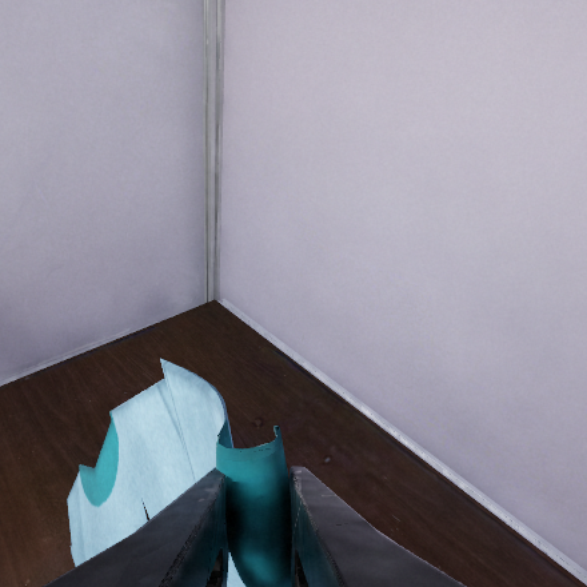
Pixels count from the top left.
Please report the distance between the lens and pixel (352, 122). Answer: 634 millimetres
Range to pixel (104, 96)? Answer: 680 millimetres
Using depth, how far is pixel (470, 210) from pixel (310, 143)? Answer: 293 millimetres
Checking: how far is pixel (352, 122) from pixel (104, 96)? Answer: 417 millimetres
